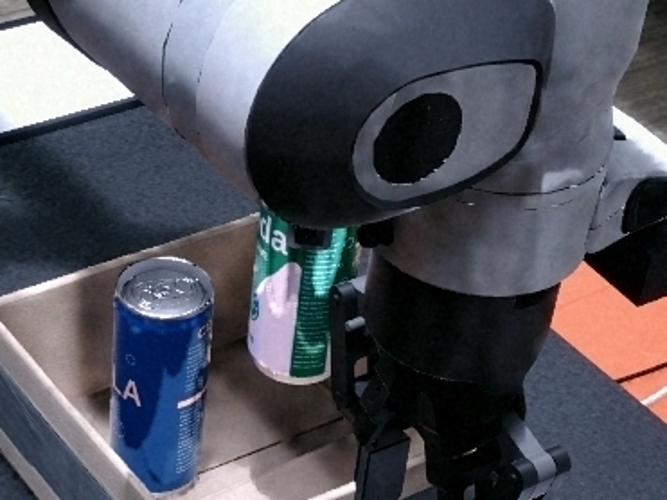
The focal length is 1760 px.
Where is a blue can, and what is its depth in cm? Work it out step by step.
Location: (169, 286)
Edges: (111, 375), (208, 379)
Span in the image = √((208 - 111)² + (379 - 375)²) = 97 px
Physical span ≈ 5.2 cm
Distance from the camera = focal length × physical span / span in the image = 1760 × 5.2 / 97 = 94.4 cm
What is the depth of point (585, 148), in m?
0.615
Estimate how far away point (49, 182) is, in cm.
122.1
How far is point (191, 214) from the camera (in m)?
1.213
